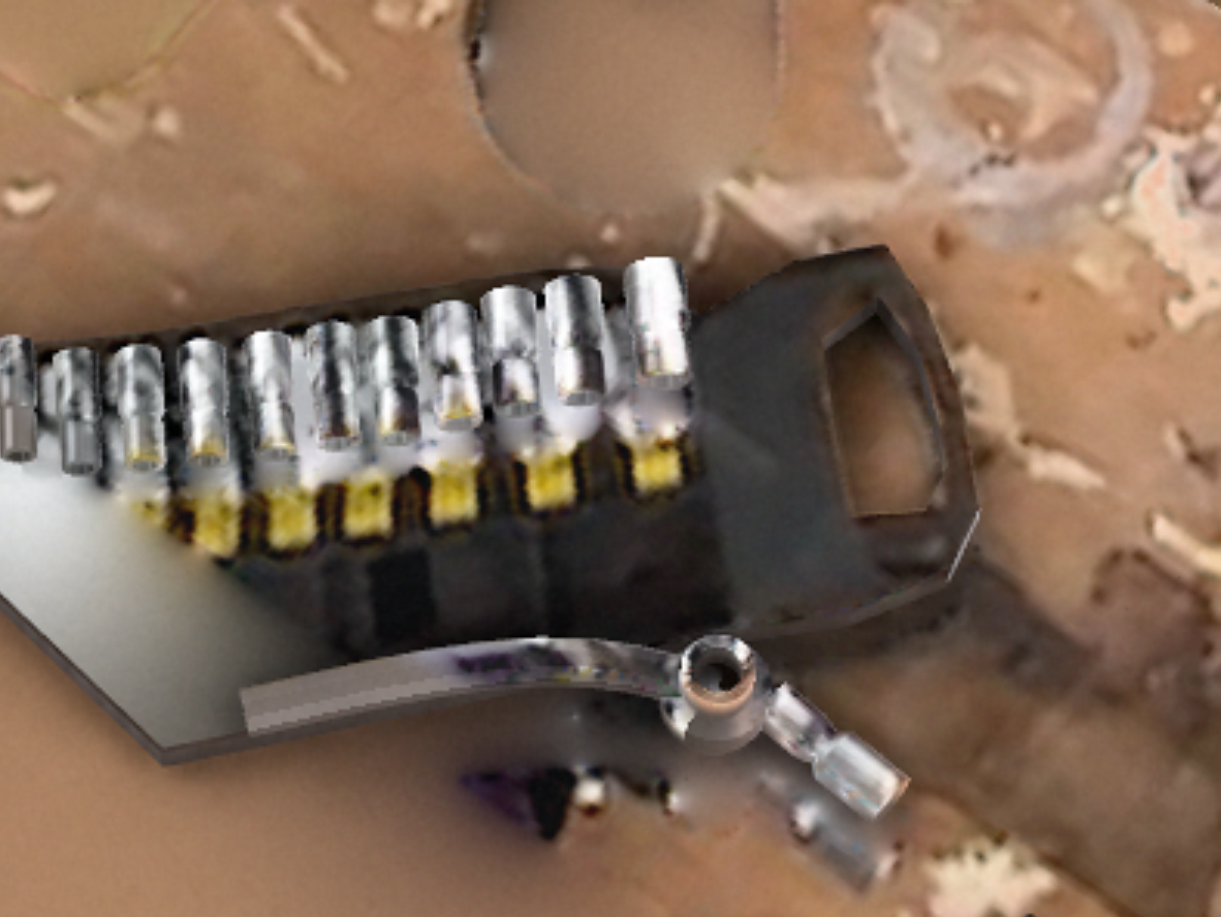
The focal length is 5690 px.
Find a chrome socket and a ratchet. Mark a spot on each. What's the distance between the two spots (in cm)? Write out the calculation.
Chrome socket: pixel (447, 348), depth ≈ 154.1 cm
Ratchet: pixel (714, 692), depth ≈ 151.2 cm
Offset in the image plane ≈ 11.7 cm
Depth offset = 154.1 - 151.2 = 2.9 cm
Total distance = sqrt(offset in the image plane^2 + depth offset^2) = sqrt(11.7^2 + 2.9^2) = 12.1 cm
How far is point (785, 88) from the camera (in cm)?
160.3
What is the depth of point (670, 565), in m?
1.535
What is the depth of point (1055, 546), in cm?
155.3
